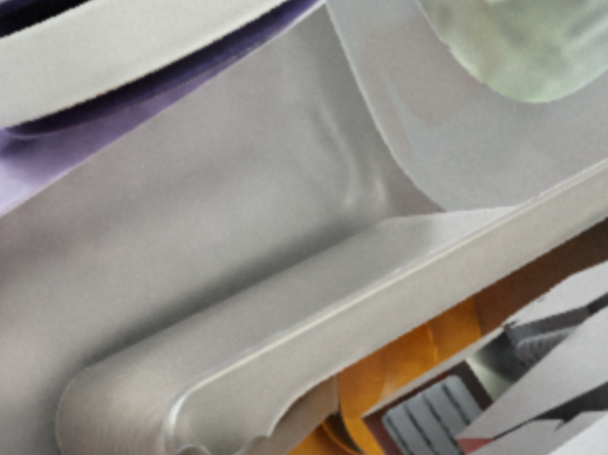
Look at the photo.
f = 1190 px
Judging from the image, how far is the spot at (523, 251) from the spot at (65, 272) (centimeters)?
11.8
Judging from the image, how far is the spot at (105, 430) from the spot at (586, 245) (centimeters)?
14.5
Judging from the image, how far is the spot at (391, 247) from the spot at (253, 40) (centimeters)?
12.5
nearer the camera? the spot at (65, 272) or the spot at (372, 314)
spot at (372, 314)
which one closer to camera, the spot at (586, 245) or the spot at (105, 430)?
spot at (105, 430)
